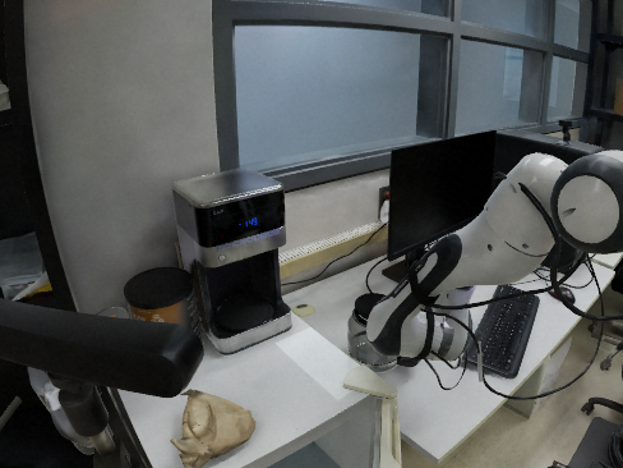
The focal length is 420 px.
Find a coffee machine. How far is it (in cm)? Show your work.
Position in the image: (243, 284)
Edges: (225, 171), (250, 346)
Span in the image = sqrt((250 - 225)**2 + (346 - 171)**2) = 177 px
True span ~ 39.9 cm
Distance = focal length * true span / span in the image = 420 * 39.9 / 177 = 94.7 cm
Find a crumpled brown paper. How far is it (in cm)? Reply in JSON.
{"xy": [226, 431], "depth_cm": 63.5}
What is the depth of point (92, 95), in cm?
73.0
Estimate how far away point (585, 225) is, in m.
0.365
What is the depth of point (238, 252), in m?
0.826
